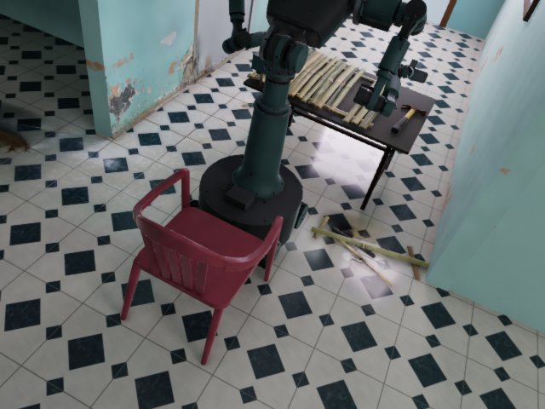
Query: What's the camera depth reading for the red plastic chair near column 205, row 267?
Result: I'd estimate 1.4 metres.
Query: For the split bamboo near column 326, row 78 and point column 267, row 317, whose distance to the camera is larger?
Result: My answer is the split bamboo near column 326, row 78.
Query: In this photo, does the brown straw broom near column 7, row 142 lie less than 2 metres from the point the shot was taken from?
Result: Nope.
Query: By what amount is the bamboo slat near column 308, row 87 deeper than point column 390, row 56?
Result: Estimated 0.8 metres.
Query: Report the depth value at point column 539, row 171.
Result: 1.6 metres from the camera.
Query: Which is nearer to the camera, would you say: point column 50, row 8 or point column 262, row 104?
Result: Point column 262, row 104 is in front.
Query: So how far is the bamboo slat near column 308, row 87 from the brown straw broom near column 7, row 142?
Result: 1.6 metres
